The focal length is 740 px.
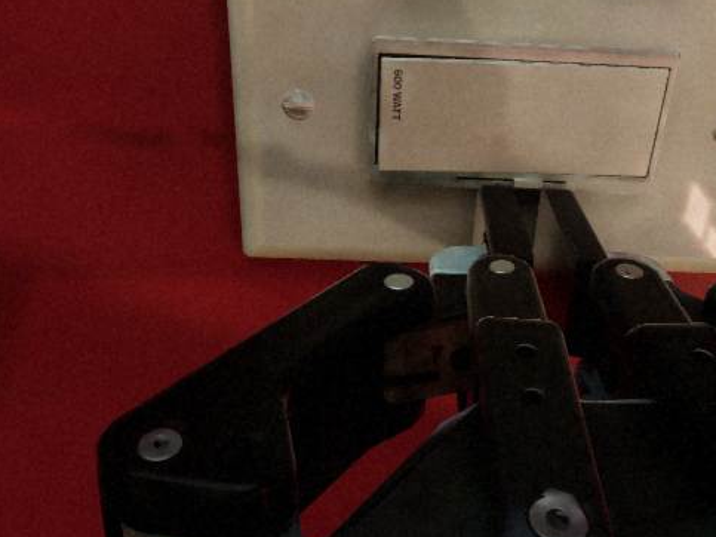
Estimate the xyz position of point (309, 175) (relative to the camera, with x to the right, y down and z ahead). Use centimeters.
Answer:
(-1.0, -2.2, 16.9)

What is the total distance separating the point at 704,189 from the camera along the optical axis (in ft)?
0.542

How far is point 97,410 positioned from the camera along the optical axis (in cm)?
21.6

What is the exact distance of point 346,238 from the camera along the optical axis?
0.580 ft

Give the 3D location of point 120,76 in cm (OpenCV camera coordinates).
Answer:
(-5.1, -4.3, 16.6)

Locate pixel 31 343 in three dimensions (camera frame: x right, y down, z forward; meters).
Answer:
(-0.084, 0.019, 0.205)

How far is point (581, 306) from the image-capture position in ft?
0.454

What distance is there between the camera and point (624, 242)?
173mm

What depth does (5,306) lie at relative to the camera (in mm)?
199

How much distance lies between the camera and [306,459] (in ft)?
0.372

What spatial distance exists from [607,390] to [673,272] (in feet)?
0.227

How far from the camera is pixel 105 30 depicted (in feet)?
0.529

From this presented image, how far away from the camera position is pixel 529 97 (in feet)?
0.503
